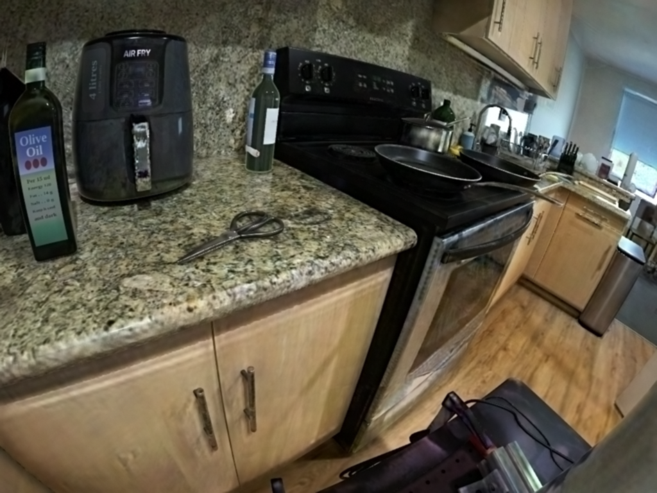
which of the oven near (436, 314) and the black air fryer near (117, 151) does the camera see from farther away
oven

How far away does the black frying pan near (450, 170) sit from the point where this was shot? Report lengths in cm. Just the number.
84.2

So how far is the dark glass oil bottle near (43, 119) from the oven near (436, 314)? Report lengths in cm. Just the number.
87.1

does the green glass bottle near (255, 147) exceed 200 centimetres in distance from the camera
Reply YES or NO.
NO.

